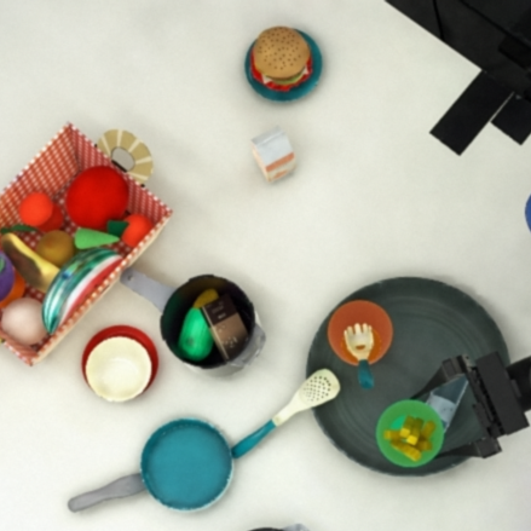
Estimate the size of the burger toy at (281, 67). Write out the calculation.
Actual size: about 8.3 cm
Opposite edges: (281, 26), (281, 90)
Size in pixels = 90 - 26 = 64 px
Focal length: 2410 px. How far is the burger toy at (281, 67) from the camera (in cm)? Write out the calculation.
Distance from the camera = focal length * actual size / size in pixels = 2410 * 8.3 / 64 = 312.5 cm
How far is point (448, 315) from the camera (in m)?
2.98
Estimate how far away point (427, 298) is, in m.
2.98
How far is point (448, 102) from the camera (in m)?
3.04
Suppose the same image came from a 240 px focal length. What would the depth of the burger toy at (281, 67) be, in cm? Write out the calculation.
Distance from the camera = focal length * actual size / size in pixels = 240 * 8.3 / 64 = 31.1 cm
